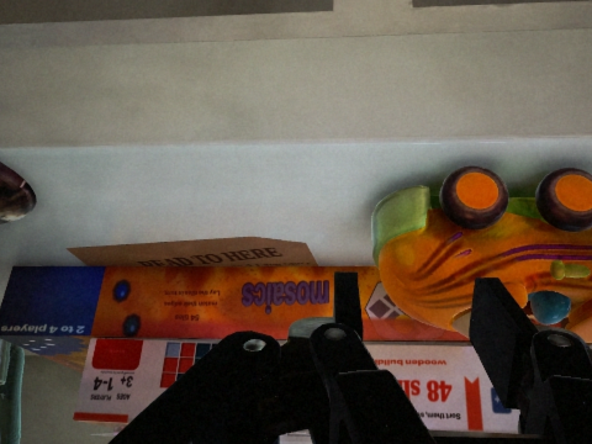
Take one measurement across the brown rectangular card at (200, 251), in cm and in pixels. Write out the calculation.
Physical size ≈ 15.9 cm
Opposite edges: (70, 251), (310, 251)
Apparent size = 310 - 70 = 240 px
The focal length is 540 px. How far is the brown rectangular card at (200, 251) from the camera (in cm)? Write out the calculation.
Depth = focal length * physical size / apparent size = 540 * 15.9 / 240 = 35.8 cm
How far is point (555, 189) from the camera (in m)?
0.235
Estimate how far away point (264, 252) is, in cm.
34.5
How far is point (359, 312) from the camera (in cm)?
14.1
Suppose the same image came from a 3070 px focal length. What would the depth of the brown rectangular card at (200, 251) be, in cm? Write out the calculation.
Depth = focal length * physical size / apparent size = 3070 * 15.9 / 240 = 203.4 cm
